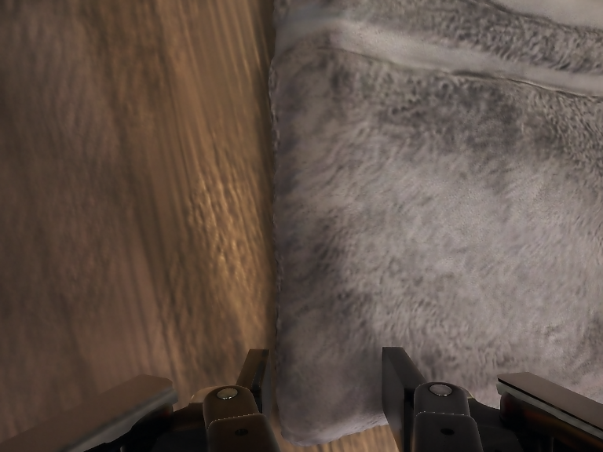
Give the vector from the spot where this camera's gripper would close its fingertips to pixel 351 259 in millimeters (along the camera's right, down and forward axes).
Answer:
(10, -40, 4)

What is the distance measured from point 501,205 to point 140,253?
0.431 ft

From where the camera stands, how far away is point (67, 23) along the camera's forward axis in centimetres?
15.1

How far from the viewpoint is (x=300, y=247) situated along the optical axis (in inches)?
6.41

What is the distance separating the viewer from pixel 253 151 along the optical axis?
0.171m

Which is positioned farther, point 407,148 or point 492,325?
point 492,325

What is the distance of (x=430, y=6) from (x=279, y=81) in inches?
2.26

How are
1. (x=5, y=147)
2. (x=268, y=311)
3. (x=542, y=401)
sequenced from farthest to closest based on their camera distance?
(x=268, y=311)
(x=5, y=147)
(x=542, y=401)

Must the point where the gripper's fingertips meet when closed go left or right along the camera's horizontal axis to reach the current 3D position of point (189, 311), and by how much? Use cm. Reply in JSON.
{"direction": "left", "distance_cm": 4.7}

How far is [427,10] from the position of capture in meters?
0.160

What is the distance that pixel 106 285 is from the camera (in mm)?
160

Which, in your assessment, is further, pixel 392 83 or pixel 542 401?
pixel 392 83

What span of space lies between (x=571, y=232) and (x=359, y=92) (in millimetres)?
104

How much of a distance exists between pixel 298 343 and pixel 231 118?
8.2 centimetres

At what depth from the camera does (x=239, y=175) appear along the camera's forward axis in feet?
0.558

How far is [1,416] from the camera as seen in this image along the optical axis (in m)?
0.154

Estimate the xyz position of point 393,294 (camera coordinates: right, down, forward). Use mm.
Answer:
(34, 25, 173)

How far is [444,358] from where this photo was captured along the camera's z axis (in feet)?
0.580

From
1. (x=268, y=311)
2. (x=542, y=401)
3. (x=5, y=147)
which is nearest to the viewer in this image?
(x=542, y=401)

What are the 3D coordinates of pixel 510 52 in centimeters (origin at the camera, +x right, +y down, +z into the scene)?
(7.8, -6.5, 17.7)

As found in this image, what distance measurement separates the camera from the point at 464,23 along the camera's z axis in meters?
0.165

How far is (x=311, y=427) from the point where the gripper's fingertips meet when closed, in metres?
0.018

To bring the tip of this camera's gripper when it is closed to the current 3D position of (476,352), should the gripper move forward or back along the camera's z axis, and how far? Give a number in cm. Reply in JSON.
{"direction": "forward", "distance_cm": 1.9}

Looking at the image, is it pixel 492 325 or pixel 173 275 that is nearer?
pixel 173 275

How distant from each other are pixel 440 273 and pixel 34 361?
14.5 cm

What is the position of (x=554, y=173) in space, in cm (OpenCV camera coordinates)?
(9.5, -2.0, 17.8)

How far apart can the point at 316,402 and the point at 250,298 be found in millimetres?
43
